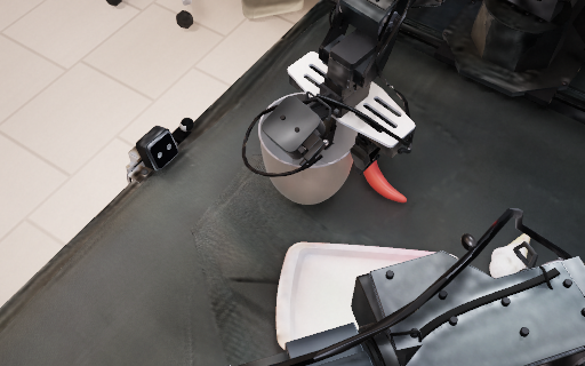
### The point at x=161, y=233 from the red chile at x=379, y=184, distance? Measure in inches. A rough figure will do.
It's about 12in.

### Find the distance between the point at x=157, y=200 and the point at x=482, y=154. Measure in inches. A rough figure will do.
It's about 18in.

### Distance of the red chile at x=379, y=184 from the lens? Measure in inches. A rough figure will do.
Estimated at 36in.

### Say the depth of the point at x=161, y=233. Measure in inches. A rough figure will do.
I'd estimate 35in.

